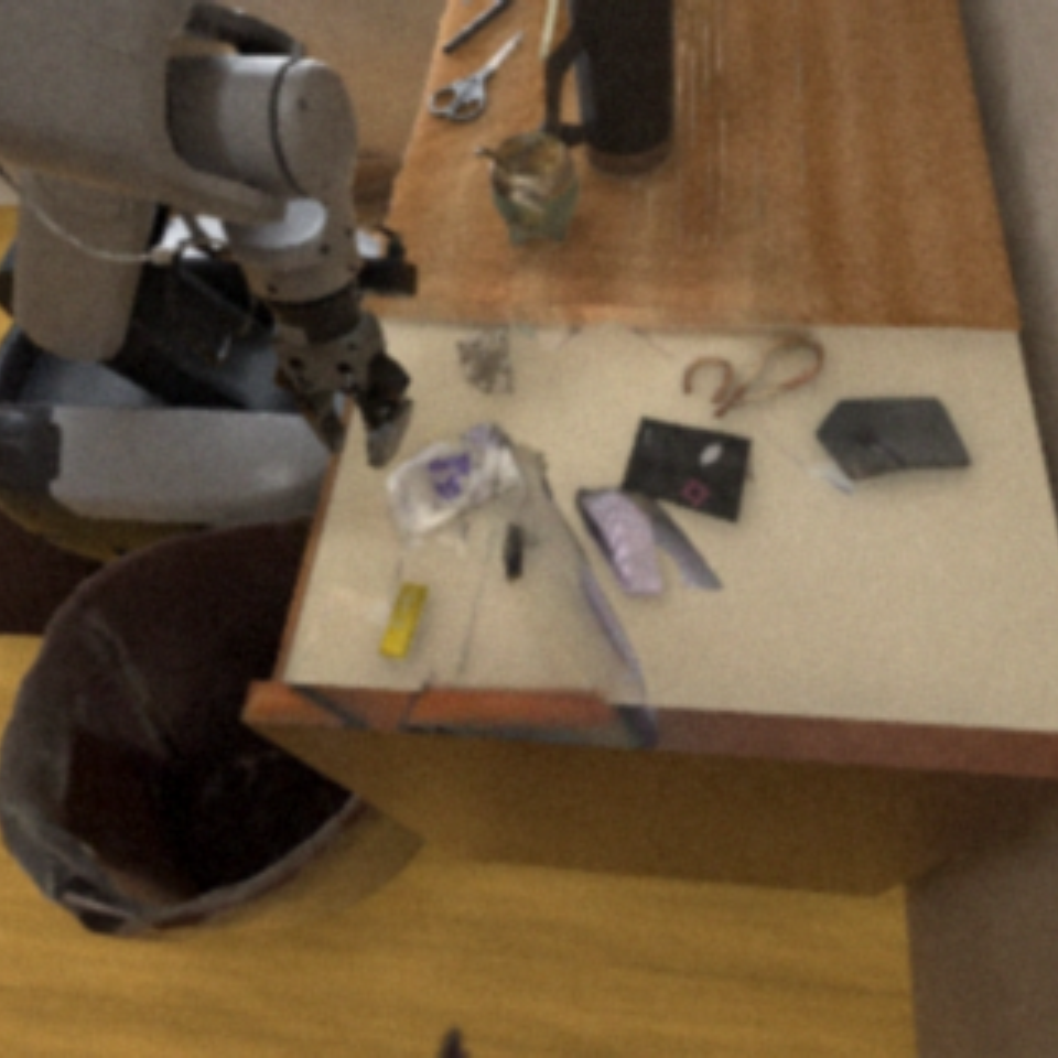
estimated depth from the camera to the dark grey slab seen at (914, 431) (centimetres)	68.8
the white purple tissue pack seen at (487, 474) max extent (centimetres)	11.2
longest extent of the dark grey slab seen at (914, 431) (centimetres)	10.8
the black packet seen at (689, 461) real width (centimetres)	9.6
